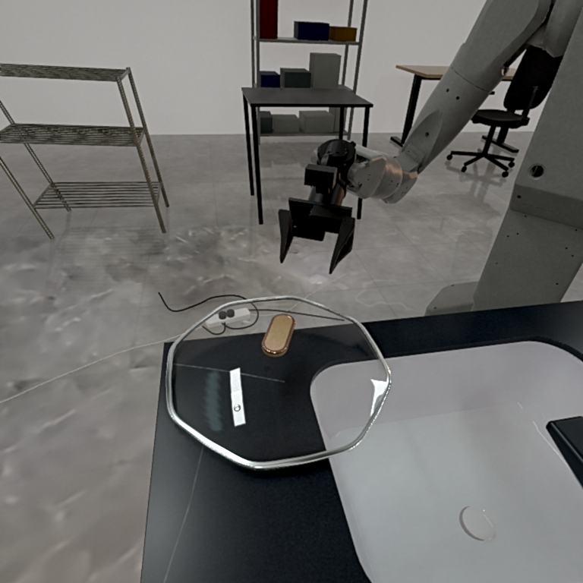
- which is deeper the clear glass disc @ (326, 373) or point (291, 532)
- the clear glass disc @ (326, 373)
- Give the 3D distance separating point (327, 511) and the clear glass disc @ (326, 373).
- 16.1 centimeters
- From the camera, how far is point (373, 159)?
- 70.3 centimeters
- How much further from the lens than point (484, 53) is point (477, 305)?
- 24.1 centimeters
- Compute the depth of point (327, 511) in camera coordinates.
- 40.2 centimeters
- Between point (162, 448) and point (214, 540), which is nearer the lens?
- point (214, 540)
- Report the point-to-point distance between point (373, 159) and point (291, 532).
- 59.6 centimeters
